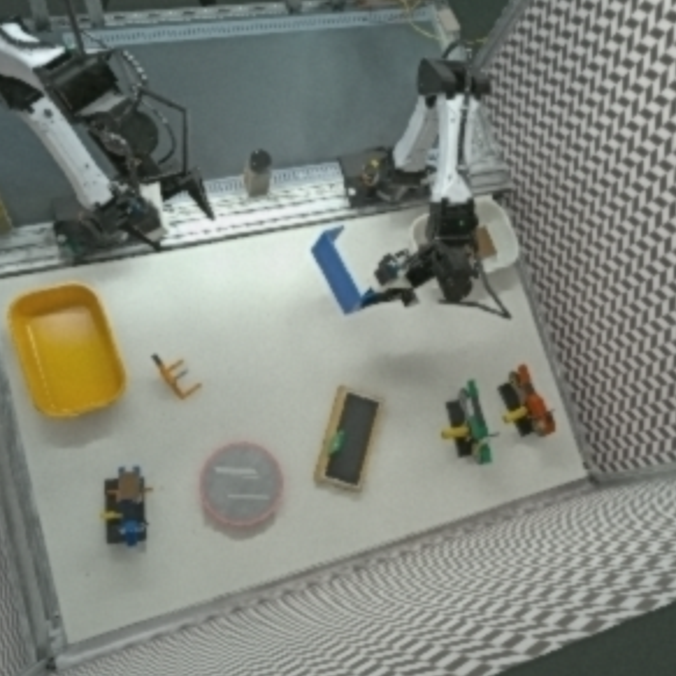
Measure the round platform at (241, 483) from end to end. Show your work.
True size ≈ 15.9 cm
Edges: (241, 441), (241, 524)
Size in the image = 524 - 441 = 83 px
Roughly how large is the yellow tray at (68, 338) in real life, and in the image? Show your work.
True size ≈ 24.7 cm
Edges: (47, 285), (86, 411)
Size in the image = √((86 - 47)² + (411 - 285)²) = 132 px
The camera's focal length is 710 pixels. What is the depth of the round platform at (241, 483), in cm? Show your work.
Distance = focal length × true size / size in the image = 710 × 15.9 / 83 = 136.0 cm
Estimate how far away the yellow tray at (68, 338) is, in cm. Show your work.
Distance = focal length × true size / size in the image = 710 × 24.7 / 132 = 132.9 cm
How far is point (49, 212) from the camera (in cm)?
140.9
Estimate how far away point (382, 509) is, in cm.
144.9
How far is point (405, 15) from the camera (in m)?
1.74
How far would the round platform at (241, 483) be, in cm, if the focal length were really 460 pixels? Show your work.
Distance = focal length × true size / size in the image = 460 × 15.9 / 83 = 88.1 cm
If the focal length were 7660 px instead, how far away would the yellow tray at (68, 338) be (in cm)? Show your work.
Distance = focal length × true size / size in the image = 7660 × 24.7 / 132 = 1433.3 cm
